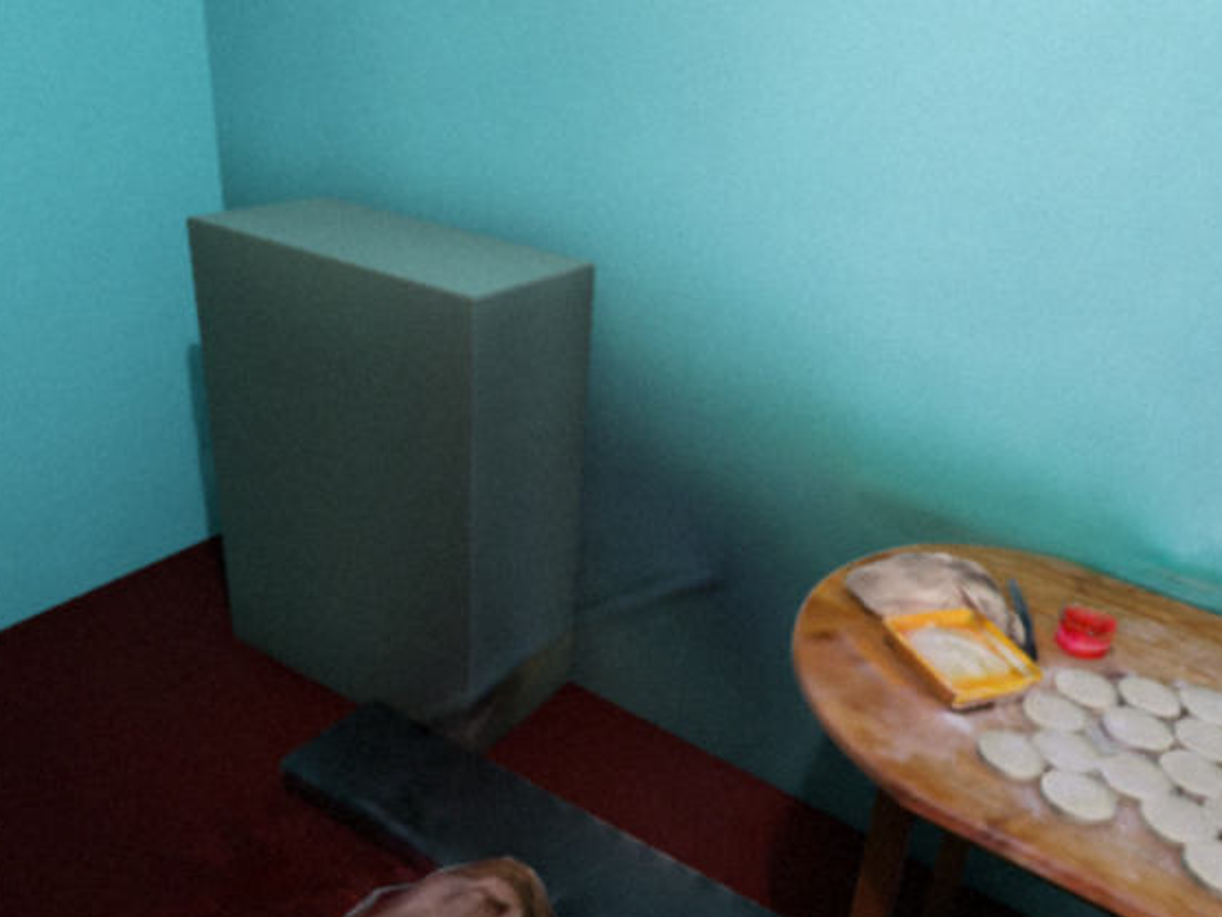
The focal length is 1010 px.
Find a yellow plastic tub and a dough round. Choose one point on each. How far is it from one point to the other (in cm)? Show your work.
Yellow plastic tub: at (988, 672), depth: about 118.3 cm
Dough round: at (1058, 709), depth: about 115.4 cm
Offset in the image plane: about 8.0 cm
Depth offset = 118.3 - 115.4 = 2.9 cm
Straight-line distance = sqrt(offset in the image plane^2 + depth offset^2) = sqrt(8.0^2 + 2.9^2) = 8.5 cm
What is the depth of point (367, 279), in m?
1.68
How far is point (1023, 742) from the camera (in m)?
1.10
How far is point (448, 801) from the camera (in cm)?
181.5
